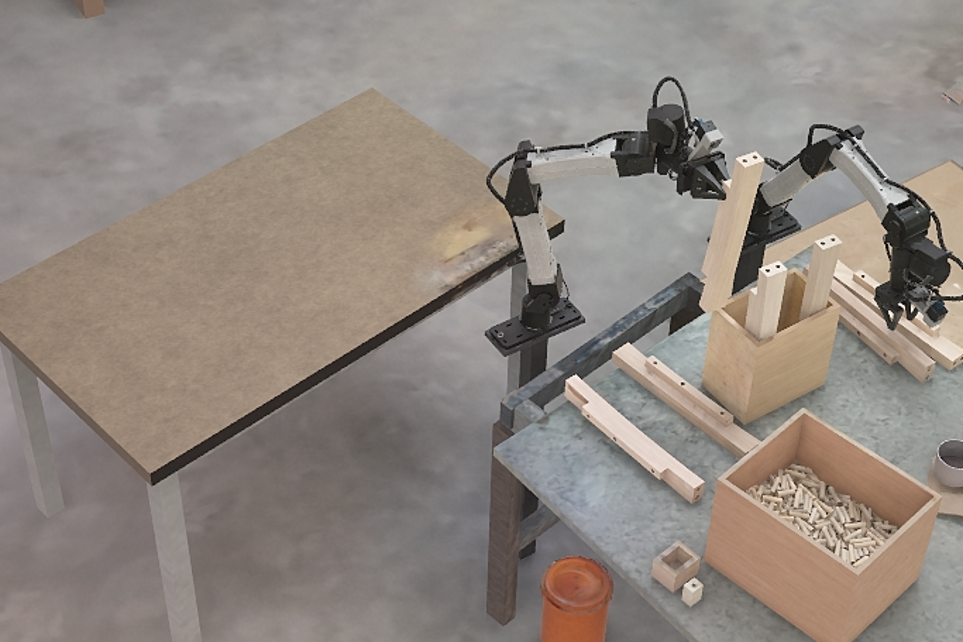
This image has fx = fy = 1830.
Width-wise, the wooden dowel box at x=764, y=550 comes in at 0.41 metres.
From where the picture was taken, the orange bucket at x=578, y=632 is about 4.17 metres away.
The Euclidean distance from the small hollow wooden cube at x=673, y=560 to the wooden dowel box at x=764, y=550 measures 0.21 metres.
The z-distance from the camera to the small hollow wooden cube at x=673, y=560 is 3.49 metres.
